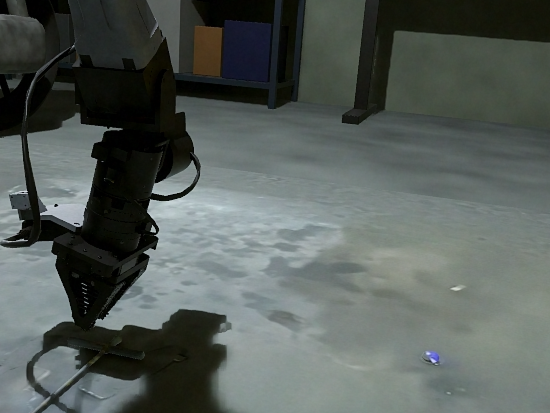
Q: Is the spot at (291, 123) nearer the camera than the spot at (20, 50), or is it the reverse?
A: the spot at (20, 50)
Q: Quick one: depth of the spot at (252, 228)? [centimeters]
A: 113 cm
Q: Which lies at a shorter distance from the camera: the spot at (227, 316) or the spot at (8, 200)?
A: the spot at (227, 316)
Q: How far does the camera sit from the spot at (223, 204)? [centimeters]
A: 127 cm
